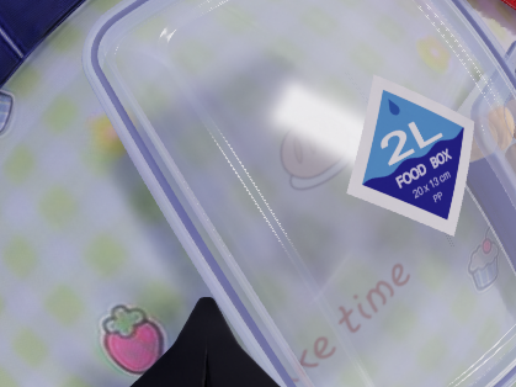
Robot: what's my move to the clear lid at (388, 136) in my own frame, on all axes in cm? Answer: Head 5.4 cm to the right, 5.9 cm up and 0.5 cm forward.
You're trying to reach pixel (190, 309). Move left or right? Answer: I'm going with left.
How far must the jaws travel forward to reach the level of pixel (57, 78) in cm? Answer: Looks like 15.7 cm.
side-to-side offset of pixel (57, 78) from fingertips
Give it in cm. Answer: Should be 11.4 cm to the left.
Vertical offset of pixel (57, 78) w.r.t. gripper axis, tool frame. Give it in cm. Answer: 7.0 cm up in the wrist view.
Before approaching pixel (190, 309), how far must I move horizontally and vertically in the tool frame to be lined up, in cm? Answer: In the end effector's frame, pointing the fingers straight at pixel (190, 309) calls for a shift of 1.1 cm to the left and 6.9 cm down.
